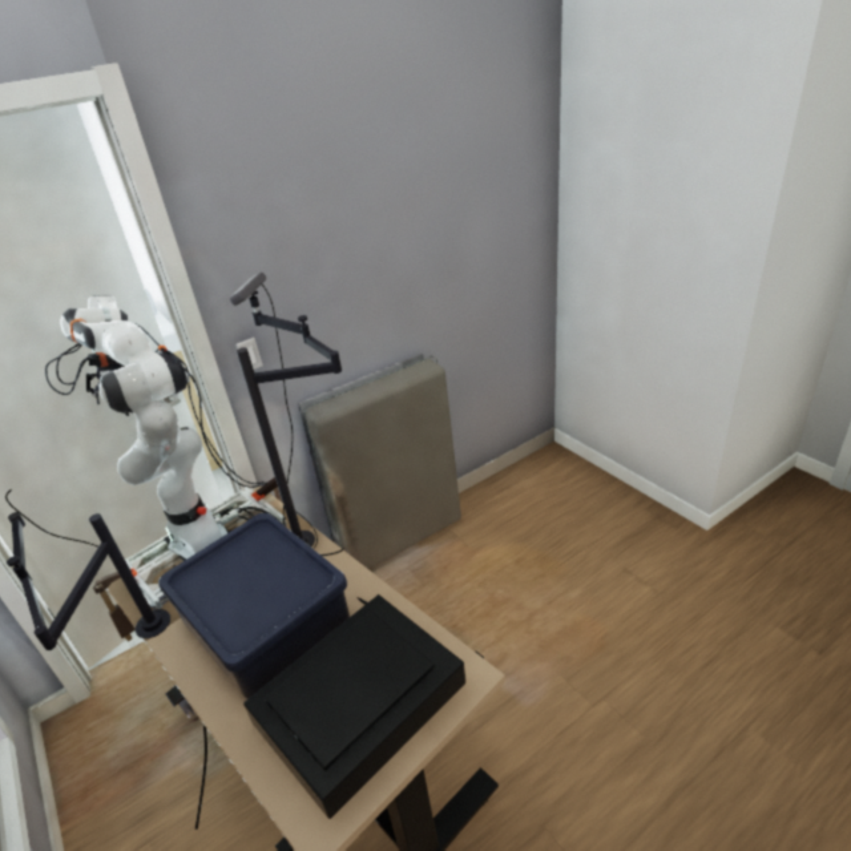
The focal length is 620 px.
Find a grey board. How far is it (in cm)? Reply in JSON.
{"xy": [358, 382], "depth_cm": 258.0}
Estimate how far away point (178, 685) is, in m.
1.665
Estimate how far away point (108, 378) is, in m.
1.579
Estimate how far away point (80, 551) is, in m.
2.416
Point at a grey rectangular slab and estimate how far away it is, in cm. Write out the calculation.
Pixel: (367, 482)
Edge pixels: (321, 483), (453, 447)
Span in pixels = √((453 - 321)² + (483 - 447)²) = 137 px
Real span ≈ 62.6 cm
Depth = focal length · real span / span in pixels = 620 · 62.6 / 137 = 283.3 cm
